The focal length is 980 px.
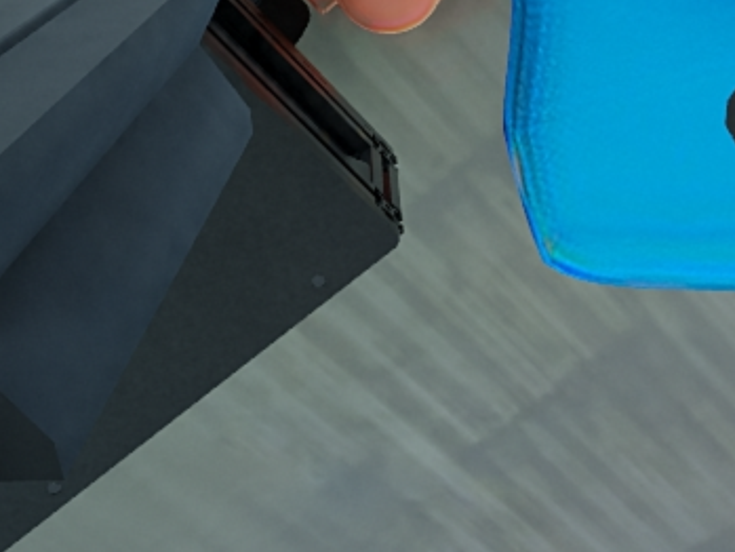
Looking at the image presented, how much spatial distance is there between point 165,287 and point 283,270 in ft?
1.837

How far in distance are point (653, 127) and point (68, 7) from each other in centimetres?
18.7

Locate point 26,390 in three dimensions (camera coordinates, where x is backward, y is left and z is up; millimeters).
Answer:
(-64, 20, -7)

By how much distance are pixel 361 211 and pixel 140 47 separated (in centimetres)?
54.5

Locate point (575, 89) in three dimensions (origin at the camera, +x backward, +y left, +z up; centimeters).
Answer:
(-23.8, -5.2, 4.6)

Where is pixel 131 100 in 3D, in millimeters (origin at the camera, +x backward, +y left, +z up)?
(-82, 19, 14)

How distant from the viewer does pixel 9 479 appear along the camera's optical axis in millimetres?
66

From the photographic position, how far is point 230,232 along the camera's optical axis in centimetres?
62.8

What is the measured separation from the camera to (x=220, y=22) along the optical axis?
669 millimetres

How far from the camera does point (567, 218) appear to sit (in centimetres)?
26.1

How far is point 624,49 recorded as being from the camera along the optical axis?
0.228 metres

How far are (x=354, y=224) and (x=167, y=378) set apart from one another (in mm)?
167

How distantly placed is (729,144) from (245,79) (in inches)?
15.22

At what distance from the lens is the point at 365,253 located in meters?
0.637

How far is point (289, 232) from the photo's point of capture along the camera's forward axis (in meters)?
0.628

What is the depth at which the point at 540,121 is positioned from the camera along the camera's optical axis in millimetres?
245

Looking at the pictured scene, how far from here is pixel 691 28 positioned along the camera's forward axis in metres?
0.222

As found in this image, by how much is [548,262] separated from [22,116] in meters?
0.221
